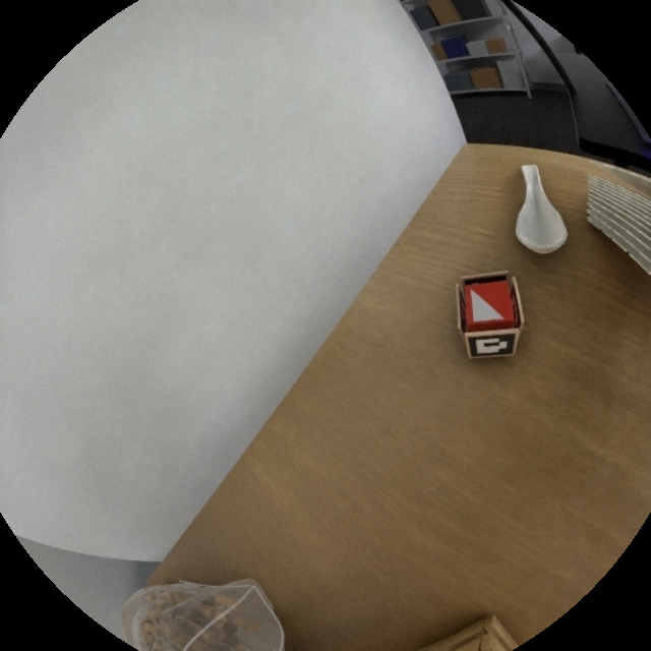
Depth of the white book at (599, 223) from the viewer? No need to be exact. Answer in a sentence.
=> The white book at (599, 223) appears at a camera distance of 10 centimeters.
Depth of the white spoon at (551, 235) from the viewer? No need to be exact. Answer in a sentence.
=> The distance between the lens and the white spoon at (551, 235) is 12 centimeters.
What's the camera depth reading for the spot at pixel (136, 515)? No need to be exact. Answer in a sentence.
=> The distance between the lens and the spot at pixel (136, 515) is 14 centimeters.
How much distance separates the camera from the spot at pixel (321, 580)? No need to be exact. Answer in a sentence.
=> The spot at pixel (321, 580) appears at a camera distance of 11 centimeters.
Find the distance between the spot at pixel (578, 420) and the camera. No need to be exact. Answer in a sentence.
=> Along the camera's viewing axis, the spot at pixel (578, 420) is 8 centimeters out.
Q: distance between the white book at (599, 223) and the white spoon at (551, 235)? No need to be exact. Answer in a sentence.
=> The straight-line distance between the white book at (599, 223) and the white spoon at (551, 235) is 5 centimeters.
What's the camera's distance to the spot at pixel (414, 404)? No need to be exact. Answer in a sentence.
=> The photo places the spot at pixel (414, 404) at a depth of 14 centimeters.
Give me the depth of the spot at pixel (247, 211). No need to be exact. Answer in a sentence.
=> Along the camera's viewing axis, the spot at pixel (247, 211) is 13 centimeters out.
